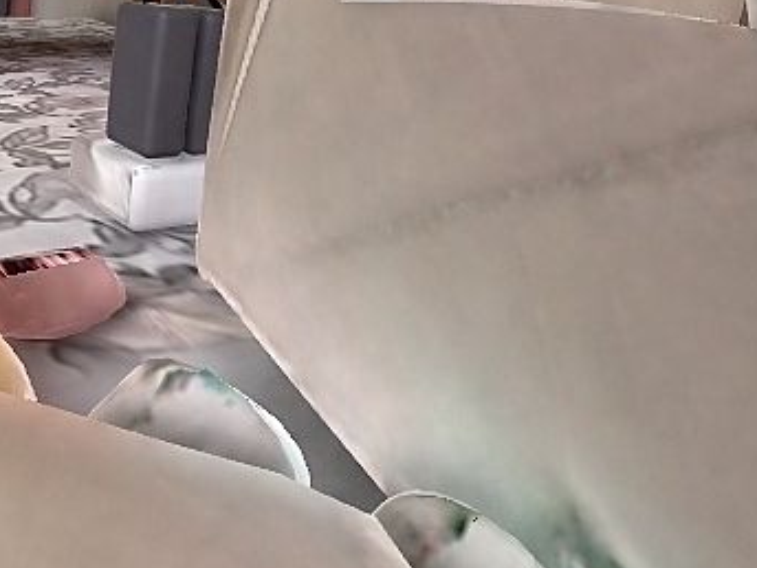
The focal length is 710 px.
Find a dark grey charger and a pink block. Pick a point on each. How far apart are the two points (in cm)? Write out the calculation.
Dark grey charger: pixel (152, 84), depth ~ 25.9 cm
Pink block: pixel (27, 282), depth ~ 16.8 cm
Gap in the image plane ~ 8.2 cm
Depth gap = 25.9 - 16.8 = 9.1 cm
Total distance = sqrt(gap in the image plane**2 + depth gap**2) = sqrt(8.2**2 + 9.1**2) = 12.2 cm
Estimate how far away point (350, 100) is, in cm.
12.7
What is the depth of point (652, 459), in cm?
8.1
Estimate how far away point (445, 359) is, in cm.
11.5
